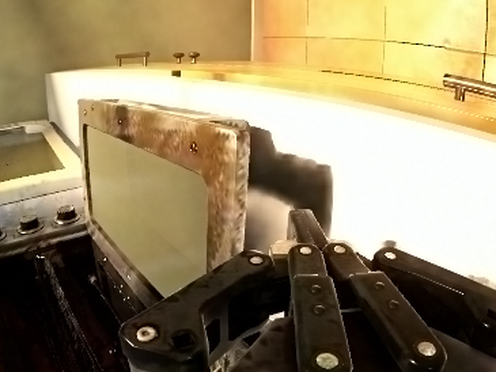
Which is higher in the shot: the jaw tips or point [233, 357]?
the jaw tips
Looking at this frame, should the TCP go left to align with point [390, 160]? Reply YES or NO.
NO
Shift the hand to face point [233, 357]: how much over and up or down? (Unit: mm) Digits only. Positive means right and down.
[-28, +117]
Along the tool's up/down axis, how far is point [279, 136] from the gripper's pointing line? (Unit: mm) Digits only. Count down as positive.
-24
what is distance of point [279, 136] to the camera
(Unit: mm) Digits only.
250
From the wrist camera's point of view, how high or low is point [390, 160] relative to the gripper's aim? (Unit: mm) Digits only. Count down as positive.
-28
